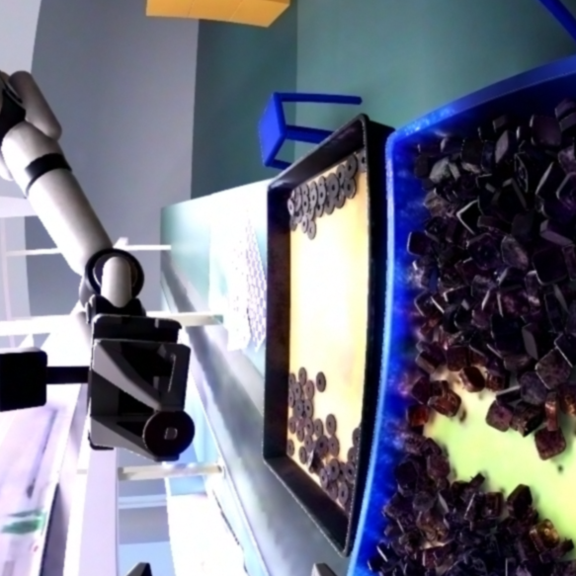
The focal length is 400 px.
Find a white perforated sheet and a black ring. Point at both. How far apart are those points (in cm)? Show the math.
White perforated sheet: pixel (240, 315), depth ≈ 98.3 cm
Black ring: pixel (181, 420), depth ≈ 21.2 cm
Difference in the image plane ≈ 11.5 cm
Depth difference = 98.3 - 21.2 = 77.1 cm
Total distance = √(difference in the image plane² + depth difference²) = √(11.5² + 77.1²) = 78.0 cm
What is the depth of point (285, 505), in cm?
73.6
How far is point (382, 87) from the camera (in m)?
1.410
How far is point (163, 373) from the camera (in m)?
0.265
